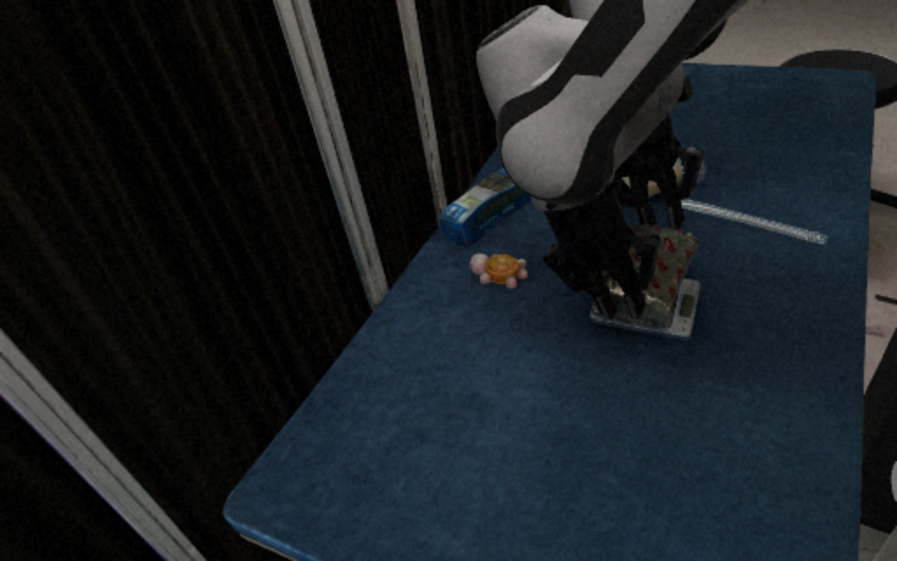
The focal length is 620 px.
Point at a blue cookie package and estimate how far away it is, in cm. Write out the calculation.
Pixel: (468, 220)
Edges: (467, 191), (494, 225)
Apparent span = sqrt((494 - 467)^2 + (225 - 191)^2) = 43 px
Real span ≈ 6.8 cm
Distance from the camera = focal length * real span / apparent span = 620 * 6.8 / 43 = 98.0 cm
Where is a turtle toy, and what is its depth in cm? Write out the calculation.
Pixel: (501, 274)
Edges: (469, 264), (527, 275)
Apparent span = sqrt((527 - 469)^2 + (275 - 264)^2) = 59 px
Real span ≈ 8.4 cm
Distance from the camera = focal length * real span / apparent span = 620 * 8.4 / 59 = 88.3 cm
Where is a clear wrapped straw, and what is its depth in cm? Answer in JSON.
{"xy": [747, 220], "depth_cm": 89.7}
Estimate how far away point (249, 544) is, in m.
0.868
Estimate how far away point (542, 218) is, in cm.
98.4
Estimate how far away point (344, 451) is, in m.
0.711
